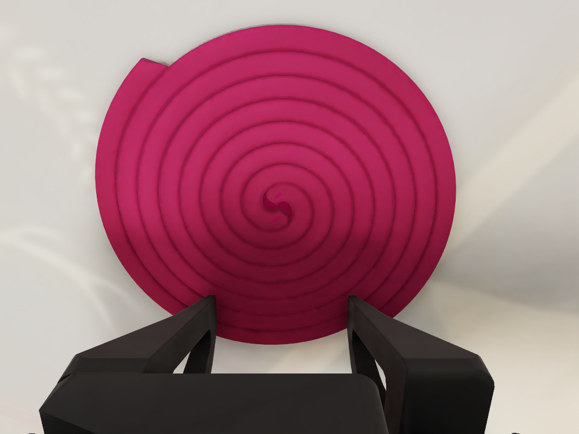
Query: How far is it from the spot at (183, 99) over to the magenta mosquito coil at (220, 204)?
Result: My estimate is 3.8 cm.
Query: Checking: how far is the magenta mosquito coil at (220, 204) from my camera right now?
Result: It's roughly 16.8 cm from the lens.
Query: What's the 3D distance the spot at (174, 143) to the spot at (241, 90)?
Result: ~2.9 cm
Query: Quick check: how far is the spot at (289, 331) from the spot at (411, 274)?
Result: 5.3 cm
